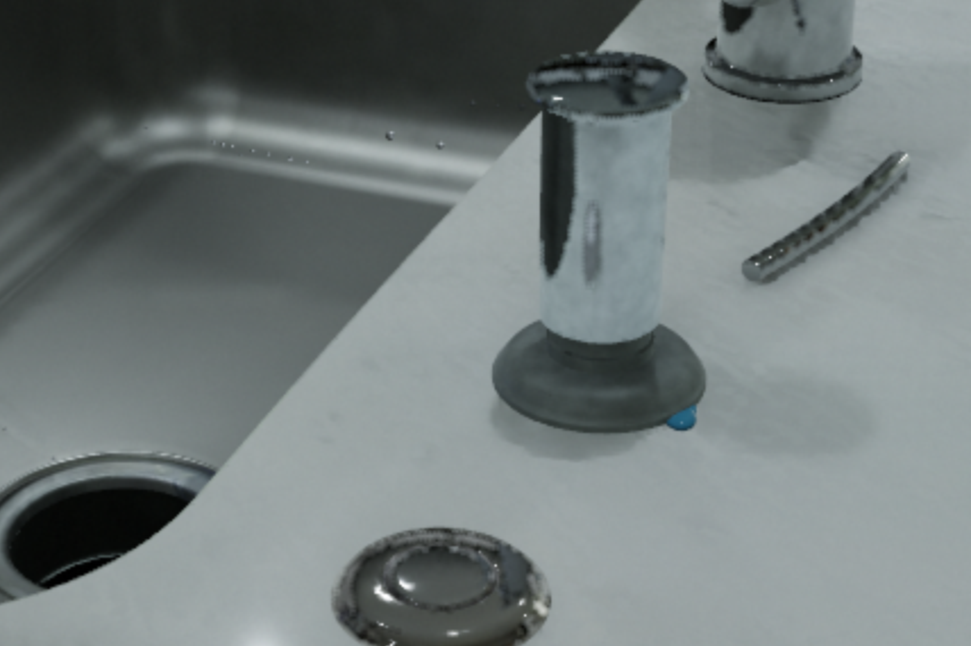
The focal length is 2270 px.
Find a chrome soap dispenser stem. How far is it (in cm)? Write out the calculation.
Location: (613, 230)
Edge pixels: (608, 50), (608, 341)
Span in the image = 341 - 50 = 291 px
Physical span ~ 6.9 cm
Depth = focal length * physical span / span in the image = 2270 * 6.9 / 291 = 53.8 cm
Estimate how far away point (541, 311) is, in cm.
55.4
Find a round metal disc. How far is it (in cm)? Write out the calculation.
Location: (457, 581)
Edge pixels: (385, 579), (494, 579)
Span in the image = 494 - 385 = 109 px
Physical span ~ 2.3 cm
Depth = focal length * physical span / span in the image = 2270 * 2.3 / 109 = 47.9 cm
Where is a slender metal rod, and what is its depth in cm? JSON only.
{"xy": [874, 189], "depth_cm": 64.3}
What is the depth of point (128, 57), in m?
1.250
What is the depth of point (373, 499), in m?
0.521
